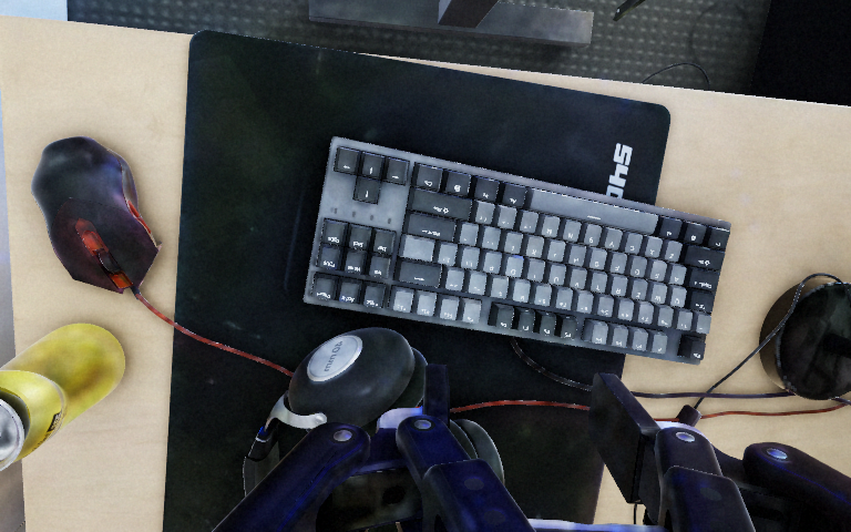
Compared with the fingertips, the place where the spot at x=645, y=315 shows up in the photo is higher.
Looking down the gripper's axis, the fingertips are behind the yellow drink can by 16 centimetres.
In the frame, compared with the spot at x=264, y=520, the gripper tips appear higher.
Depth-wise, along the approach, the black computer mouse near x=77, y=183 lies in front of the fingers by 21 centimetres.
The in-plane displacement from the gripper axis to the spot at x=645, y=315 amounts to 16 centimetres to the right and 6 centimetres down.
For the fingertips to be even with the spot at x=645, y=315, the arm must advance 27 centimetres.
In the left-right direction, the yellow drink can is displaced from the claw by 28 centimetres to the left.
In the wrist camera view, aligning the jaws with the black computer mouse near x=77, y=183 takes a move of 28 centimetres to the left and 6 centimetres up.
